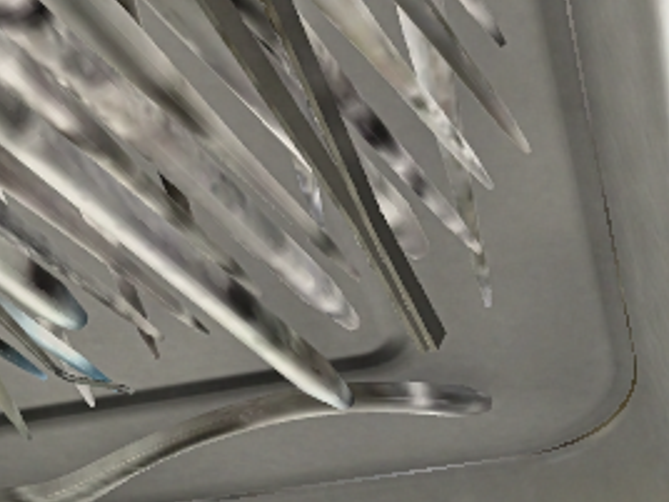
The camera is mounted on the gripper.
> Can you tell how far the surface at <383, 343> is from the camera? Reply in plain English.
The surface at <383, 343> sits about 17.7 centimeters away.
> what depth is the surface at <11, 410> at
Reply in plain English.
18.9 centimeters from the camera.
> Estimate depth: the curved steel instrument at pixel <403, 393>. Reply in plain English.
Around 18.0 centimeters.
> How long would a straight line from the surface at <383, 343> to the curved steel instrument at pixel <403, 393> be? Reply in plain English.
Best guess: 0.9 centimeters.
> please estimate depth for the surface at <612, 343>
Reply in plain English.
Roughly 17.6 centimeters.
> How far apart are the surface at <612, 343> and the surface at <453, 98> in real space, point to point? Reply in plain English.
My estimate is 5.9 centimeters.
